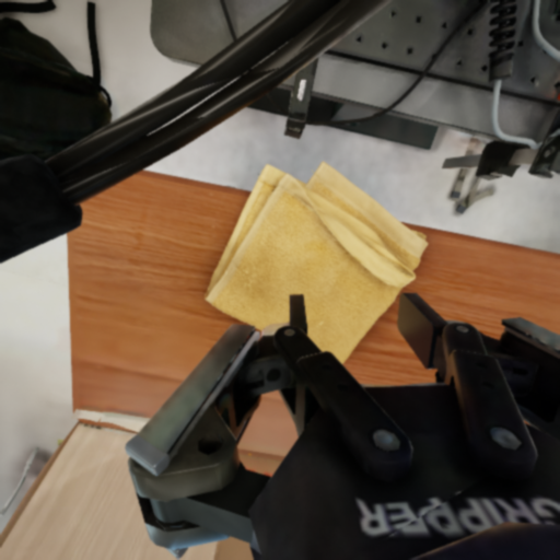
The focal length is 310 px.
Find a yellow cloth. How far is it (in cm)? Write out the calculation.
Position in the image: (343, 268)
Opposite edges: (238, 218), (394, 299)
Size in pixels = sqrt((394 - 238)**2 + (299 - 218)**2) = 176 px
Physical size ~ 18.1 cm
Depth = focal length * physical size / size in pixels = 310 * 18.1 / 176 = 31.9 cm
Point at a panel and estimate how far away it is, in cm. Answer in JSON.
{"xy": [42, 475], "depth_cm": 37.0}
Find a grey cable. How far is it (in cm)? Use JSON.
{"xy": [498, 86], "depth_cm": 27.8}
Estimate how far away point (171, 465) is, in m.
0.067
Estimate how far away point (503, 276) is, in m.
0.339
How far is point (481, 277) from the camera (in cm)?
34.0
